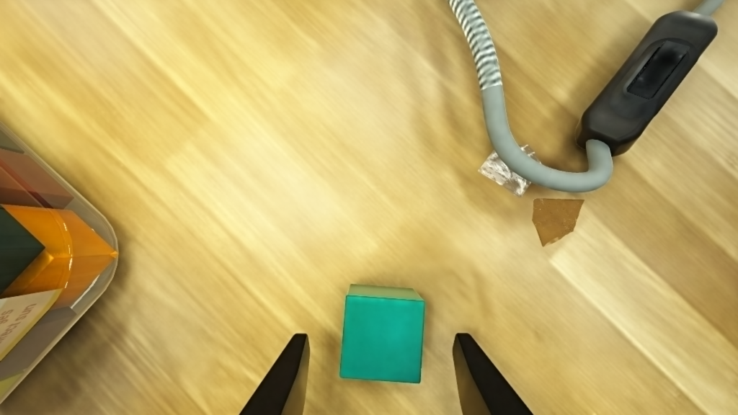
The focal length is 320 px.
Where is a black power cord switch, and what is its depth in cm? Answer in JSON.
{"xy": [685, 29], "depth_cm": 11.8}
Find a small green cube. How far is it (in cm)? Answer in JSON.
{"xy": [388, 325], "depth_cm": 10.0}
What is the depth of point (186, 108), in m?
0.13
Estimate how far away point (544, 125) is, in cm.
13.3
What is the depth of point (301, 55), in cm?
13.5
